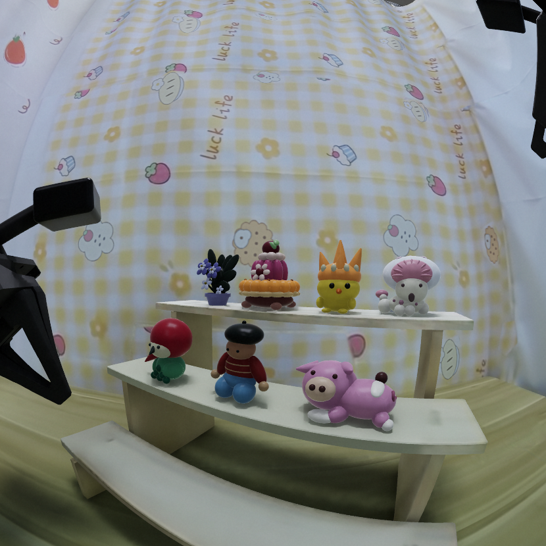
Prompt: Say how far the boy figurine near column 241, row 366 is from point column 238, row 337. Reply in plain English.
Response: My estimate is 2.0 cm.

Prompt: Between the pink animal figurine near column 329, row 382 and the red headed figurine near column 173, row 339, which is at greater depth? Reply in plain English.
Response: Looks like the red headed figurine.

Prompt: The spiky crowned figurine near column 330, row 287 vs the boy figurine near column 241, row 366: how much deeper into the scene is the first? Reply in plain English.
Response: It's 4.1 cm deeper.

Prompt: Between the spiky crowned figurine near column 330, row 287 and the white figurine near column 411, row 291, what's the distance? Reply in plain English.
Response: I get 6.4 cm.

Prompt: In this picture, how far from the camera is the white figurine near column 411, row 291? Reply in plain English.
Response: The depth is 18.4 cm.

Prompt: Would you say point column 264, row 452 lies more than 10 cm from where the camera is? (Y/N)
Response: Y

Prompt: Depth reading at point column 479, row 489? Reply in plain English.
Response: I'd say 13.9 cm.

